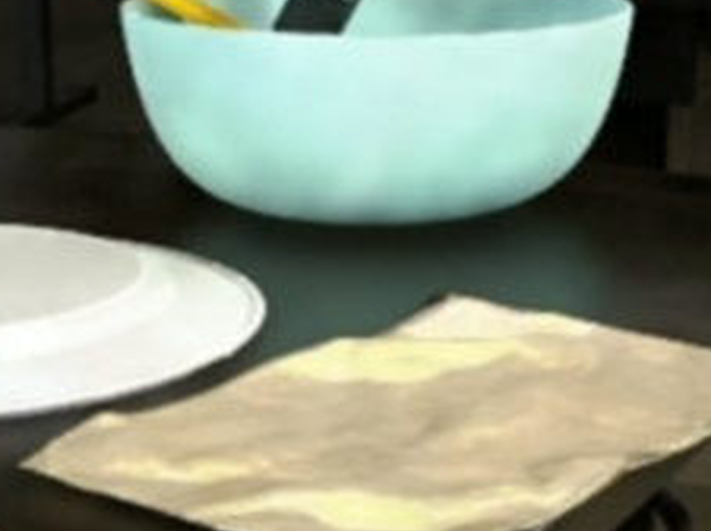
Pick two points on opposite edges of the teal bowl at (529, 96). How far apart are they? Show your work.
Actual size ≈ 15.0 cm
Opposite edges: (142, 99), (609, 99)
Apparent size = 609 − 142 = 467 px
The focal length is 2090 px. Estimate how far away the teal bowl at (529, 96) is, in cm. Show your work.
Distance = focal length × actual size / apparent size = 2090 × 15.0 / 467 = 67.1 cm
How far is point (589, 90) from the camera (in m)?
0.66
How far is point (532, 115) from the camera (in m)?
0.65
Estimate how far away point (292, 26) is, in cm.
70.0
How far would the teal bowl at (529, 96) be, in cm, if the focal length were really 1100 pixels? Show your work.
Distance = focal length × actual size / apparent size = 1100 × 15.0 / 467 = 35.3 cm
